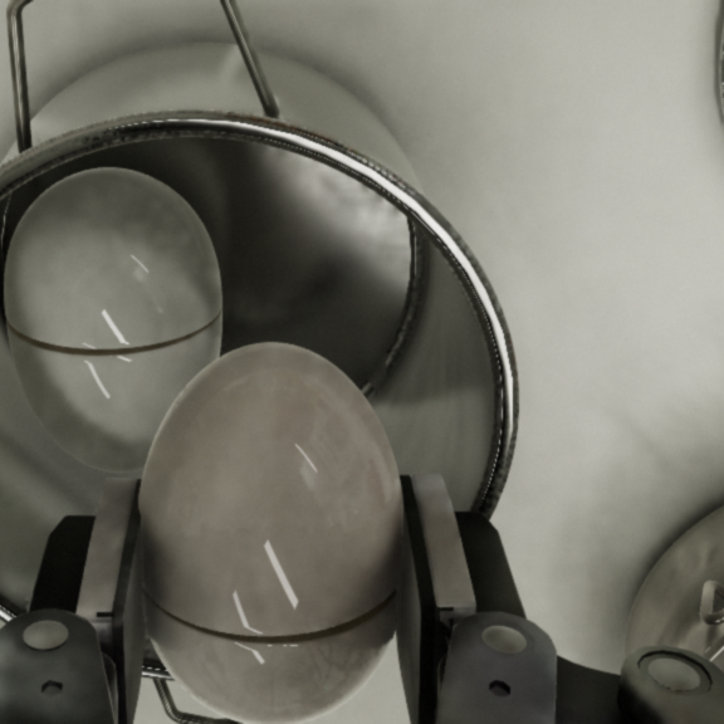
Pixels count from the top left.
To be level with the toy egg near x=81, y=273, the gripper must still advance 3 cm.
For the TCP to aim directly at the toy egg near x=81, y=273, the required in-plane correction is 3 cm left and 3 cm up.
